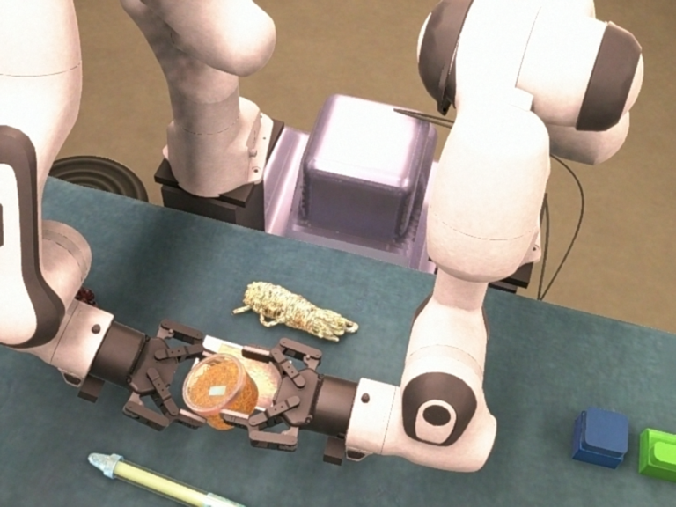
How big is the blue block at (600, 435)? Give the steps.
Actual size ≈ 8.2 cm
Endpoints: (594, 464), (607, 410)
Size in the image = √((607 - 594)² + (464 - 410)²) = 56 px
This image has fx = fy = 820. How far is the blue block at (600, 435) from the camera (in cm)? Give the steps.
Depth = focal length · actual size / size in the image = 820 · 8.2 / 56 = 120.1 cm
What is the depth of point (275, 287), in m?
1.290
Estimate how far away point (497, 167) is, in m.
0.746
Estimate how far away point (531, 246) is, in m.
1.342
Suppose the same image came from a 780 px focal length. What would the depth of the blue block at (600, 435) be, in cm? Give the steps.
Depth = focal length · actual size / size in the image = 780 · 8.2 / 56 = 114.2 cm
